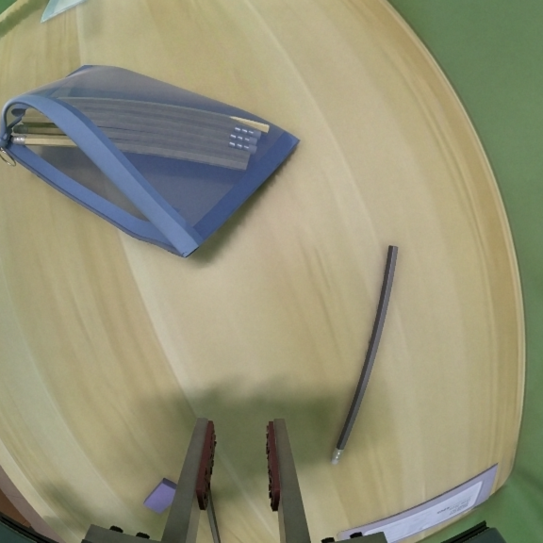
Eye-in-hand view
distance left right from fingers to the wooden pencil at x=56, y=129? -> 5 inches left.
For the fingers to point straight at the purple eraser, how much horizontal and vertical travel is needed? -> Adjust 3 inches left and 6 inches down.
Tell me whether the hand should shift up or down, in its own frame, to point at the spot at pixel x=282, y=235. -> For pointing at the spot at pixel x=282, y=235, the required vertical shift in the end effector's frame is up.
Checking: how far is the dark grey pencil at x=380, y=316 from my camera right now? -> About 7 inches from the camera.
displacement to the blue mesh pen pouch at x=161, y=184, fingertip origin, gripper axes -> Go 2 inches left, 4 inches up and 1 inch forward.
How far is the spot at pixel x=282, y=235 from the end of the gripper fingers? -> Estimated at 5 inches.
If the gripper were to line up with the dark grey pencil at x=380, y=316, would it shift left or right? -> Confirmed: right.
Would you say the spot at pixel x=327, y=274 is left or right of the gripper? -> I'm going with right.
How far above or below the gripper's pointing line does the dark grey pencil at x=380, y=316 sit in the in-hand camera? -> I'd say 1 inch up.
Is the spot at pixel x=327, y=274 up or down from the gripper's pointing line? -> For pointing at the spot at pixel x=327, y=274, the required vertical shift in the gripper's frame is up.
